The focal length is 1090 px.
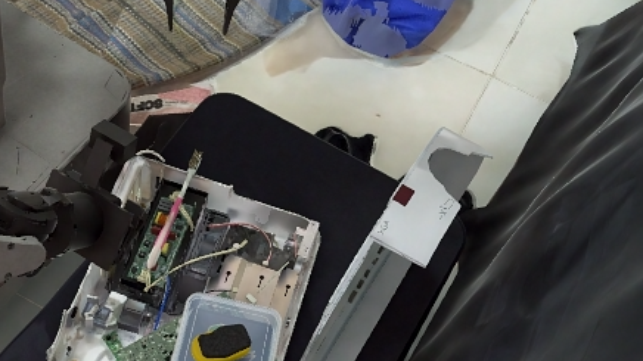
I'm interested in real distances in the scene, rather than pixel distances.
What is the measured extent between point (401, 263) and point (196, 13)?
2.452 ft

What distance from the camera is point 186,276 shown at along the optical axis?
1.281 metres

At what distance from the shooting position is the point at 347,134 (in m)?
1.845

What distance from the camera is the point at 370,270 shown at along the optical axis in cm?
138.9

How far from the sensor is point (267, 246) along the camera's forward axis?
1335 mm

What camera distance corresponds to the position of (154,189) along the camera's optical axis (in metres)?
1.419

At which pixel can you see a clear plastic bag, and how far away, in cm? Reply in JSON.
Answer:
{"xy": [269, 8], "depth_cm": 194.8}

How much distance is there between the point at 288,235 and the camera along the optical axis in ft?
4.650

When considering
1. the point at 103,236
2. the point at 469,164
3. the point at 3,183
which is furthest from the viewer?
the point at 3,183

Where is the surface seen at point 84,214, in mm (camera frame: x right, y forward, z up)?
(-233, 1066, -34)

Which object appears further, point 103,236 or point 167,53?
point 167,53

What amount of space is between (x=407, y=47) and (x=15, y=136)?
0.764 m

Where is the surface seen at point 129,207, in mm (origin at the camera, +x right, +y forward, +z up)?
(-199, 1121, -28)

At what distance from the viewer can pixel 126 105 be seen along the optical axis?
5.030 feet

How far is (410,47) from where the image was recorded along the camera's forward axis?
6.384 feet

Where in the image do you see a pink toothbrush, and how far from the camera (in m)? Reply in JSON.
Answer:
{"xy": [193, 159], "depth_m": 1.381}

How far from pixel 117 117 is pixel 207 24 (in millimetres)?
471

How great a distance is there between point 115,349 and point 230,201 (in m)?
0.244

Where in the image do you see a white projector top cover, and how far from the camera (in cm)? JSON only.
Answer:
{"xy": [409, 230], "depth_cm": 114.8}
